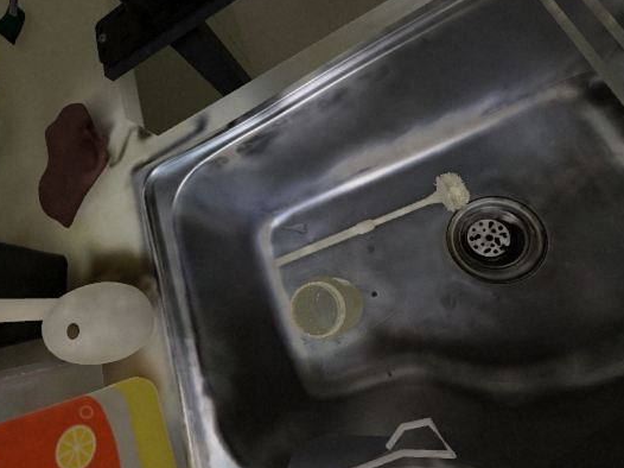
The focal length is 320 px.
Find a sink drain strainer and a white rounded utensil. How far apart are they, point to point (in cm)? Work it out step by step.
Sink drain strainer: at (503, 261), depth ≈ 41.6 cm
White rounded utensil: at (121, 317), depth ≈ 29.0 cm
Difference across the image ≈ 43.4 cm
Depth difference = 41.6 - 29.0 = 12.6 cm
Distance = √(difference across the image² + depth difference²) = √(43.4² + 12.6²) = 45.2 cm
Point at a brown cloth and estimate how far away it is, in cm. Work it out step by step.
Location: (58, 197)
Edge pixels: (41, 205), (92, 120)
Size in pixels = √((92 - 41)² + (205 - 120)²) = 99 px
Physical size ≈ 12.4 cm
Distance = focal length · physical size / size in pixels = 320 · 12.4 / 99 = 40.1 cm
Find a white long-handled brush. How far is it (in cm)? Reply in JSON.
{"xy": [449, 188], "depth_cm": 38.6}
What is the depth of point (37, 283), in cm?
35.1
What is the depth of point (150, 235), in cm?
34.5
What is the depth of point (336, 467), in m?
0.161
